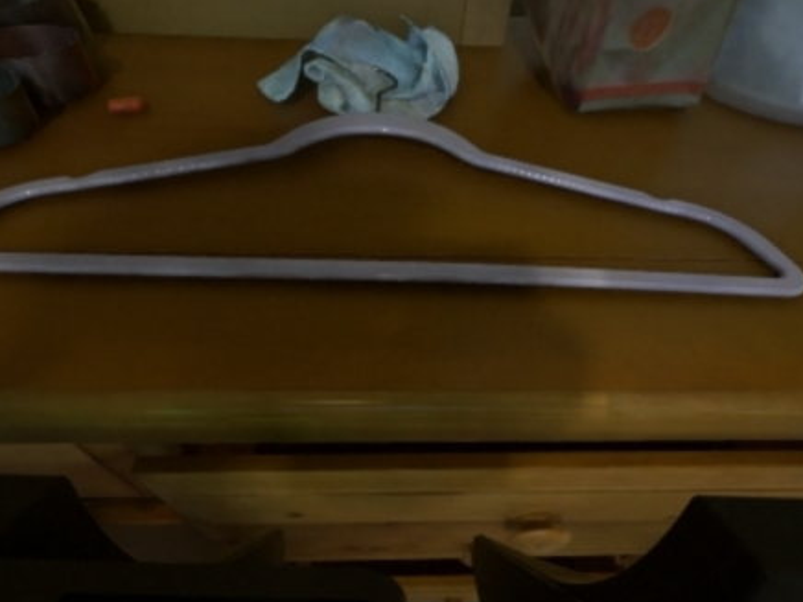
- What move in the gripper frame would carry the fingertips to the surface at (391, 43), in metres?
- Right 0.004 metres, up 0.204 metres and forward 0.301 metres.
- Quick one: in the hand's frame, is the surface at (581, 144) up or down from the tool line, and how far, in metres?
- Up 0.128 metres.
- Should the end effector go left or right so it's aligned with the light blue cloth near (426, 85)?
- Right.
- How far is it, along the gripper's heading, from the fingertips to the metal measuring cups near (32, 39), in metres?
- Around 0.274 metres.
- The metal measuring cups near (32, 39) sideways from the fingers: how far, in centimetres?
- Left 26.8 centimetres.
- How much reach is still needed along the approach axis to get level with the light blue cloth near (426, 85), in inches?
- Around 10.1 inches.
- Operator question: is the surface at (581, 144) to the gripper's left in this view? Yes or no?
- No.
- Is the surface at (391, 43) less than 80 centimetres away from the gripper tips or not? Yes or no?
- Yes.
